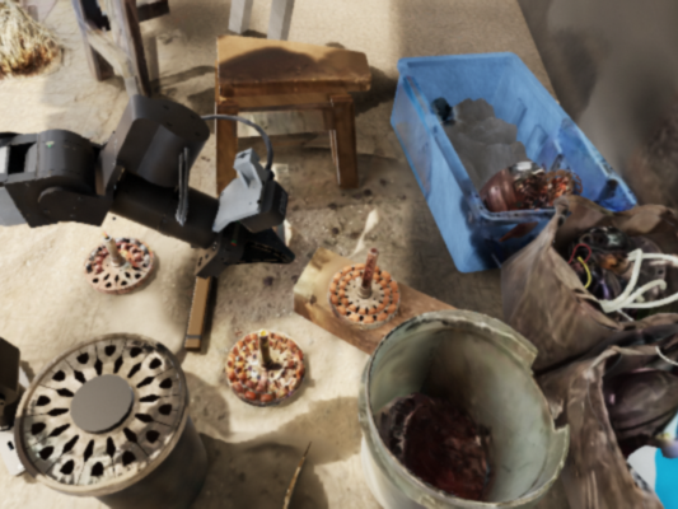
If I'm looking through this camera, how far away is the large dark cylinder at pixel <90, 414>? 18.3 inches
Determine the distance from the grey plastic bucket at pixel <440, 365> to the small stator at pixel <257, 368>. 11.7 inches
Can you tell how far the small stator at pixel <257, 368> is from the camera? 30.9 inches
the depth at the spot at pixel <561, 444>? 20.9 inches
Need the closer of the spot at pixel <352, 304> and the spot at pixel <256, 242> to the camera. the spot at pixel <256, 242>
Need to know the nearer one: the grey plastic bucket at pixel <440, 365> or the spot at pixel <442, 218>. the grey plastic bucket at pixel <440, 365>
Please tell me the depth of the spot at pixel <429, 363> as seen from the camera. 27.8 inches
